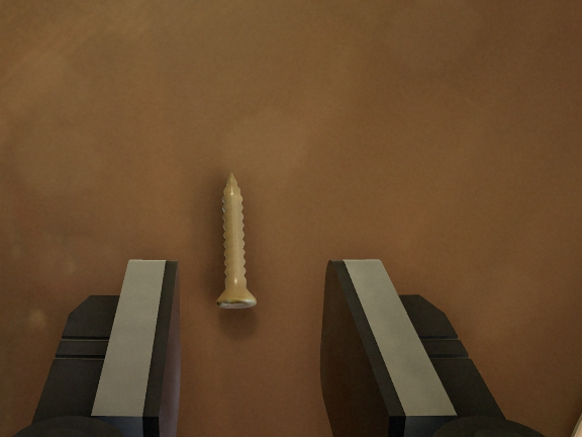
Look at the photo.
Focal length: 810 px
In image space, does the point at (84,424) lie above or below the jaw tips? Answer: Below
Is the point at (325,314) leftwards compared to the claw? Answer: Nope
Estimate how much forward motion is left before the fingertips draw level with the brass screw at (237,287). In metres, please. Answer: 0.032
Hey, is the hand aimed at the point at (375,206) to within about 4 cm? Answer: Yep
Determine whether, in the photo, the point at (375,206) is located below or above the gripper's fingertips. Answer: Above
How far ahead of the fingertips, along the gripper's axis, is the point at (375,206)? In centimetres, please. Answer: 4.5
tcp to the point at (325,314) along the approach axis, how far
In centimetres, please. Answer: 0.5
